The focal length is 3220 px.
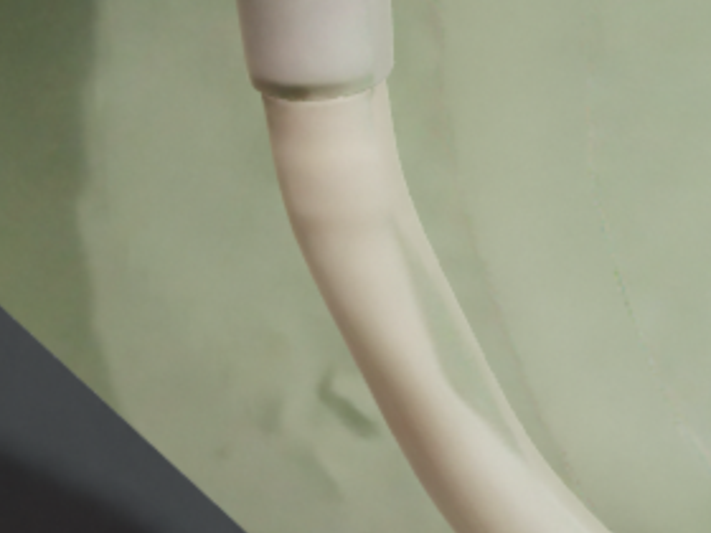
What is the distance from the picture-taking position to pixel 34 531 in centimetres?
24.3

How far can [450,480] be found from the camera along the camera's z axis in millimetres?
741

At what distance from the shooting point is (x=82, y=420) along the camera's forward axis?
0.797 ft

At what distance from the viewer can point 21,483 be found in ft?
0.778

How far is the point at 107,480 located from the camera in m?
0.243

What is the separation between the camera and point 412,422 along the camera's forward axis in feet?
2.409

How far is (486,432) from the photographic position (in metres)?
0.737

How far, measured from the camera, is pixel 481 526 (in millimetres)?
747
